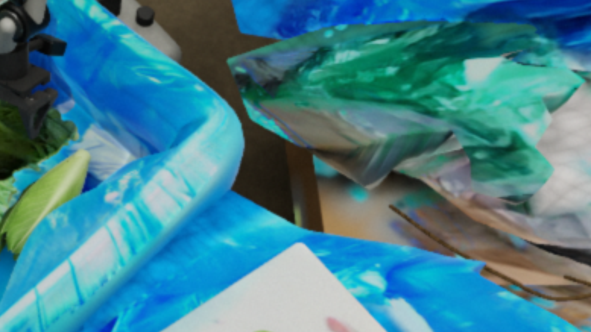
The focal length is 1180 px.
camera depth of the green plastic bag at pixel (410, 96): 7.3 ft
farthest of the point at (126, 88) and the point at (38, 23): The point at (126, 88)
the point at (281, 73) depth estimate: 7.1 ft
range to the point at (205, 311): 5.4 ft
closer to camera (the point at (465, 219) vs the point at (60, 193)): The point at (60, 193)
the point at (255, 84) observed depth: 7.1 ft
